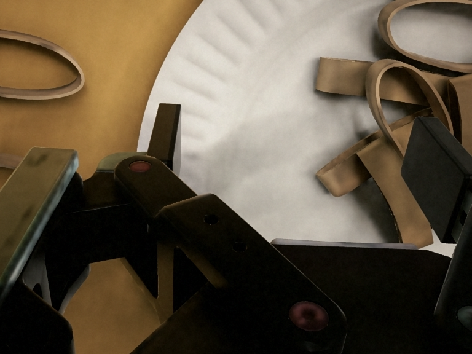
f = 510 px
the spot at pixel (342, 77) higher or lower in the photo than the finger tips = higher
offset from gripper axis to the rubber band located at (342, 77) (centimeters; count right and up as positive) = 2.3, 0.5
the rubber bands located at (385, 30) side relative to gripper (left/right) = right
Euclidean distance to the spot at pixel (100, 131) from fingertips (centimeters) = 8.6
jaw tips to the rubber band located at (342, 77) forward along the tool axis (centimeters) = 3.4
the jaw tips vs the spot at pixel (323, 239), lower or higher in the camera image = higher
